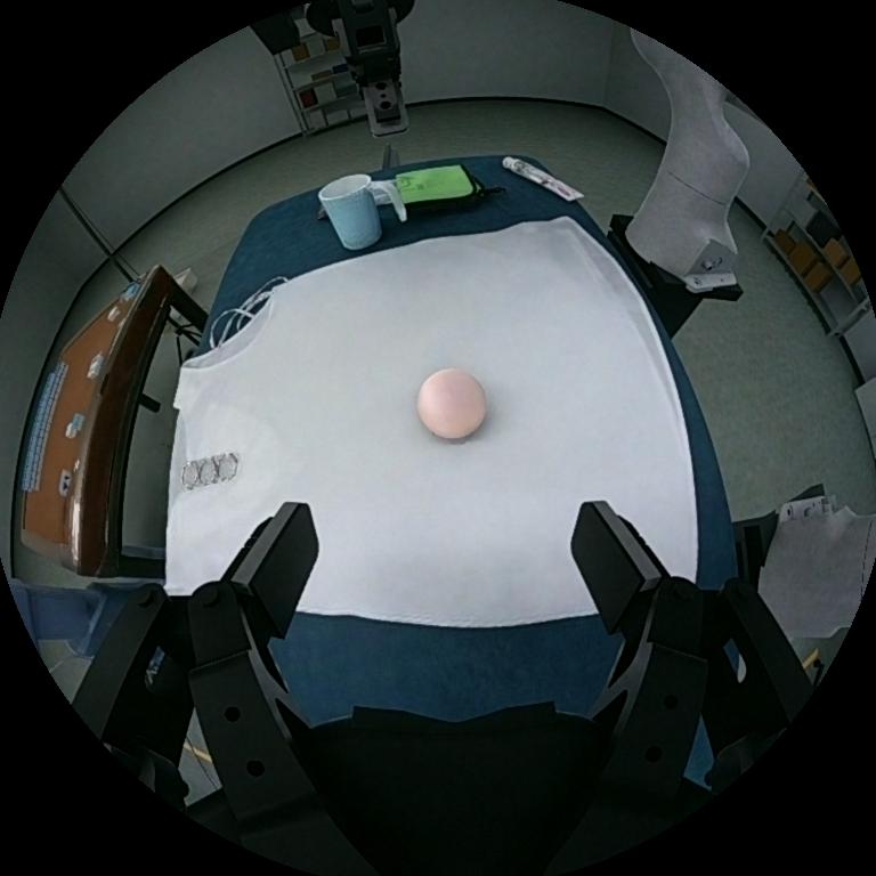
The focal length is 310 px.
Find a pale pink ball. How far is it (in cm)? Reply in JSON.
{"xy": [445, 400], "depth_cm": 24.7}
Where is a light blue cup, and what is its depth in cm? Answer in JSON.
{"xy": [353, 201], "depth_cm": 32.3}
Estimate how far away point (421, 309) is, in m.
0.353
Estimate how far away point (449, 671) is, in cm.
22.9
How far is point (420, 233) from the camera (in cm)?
40.9
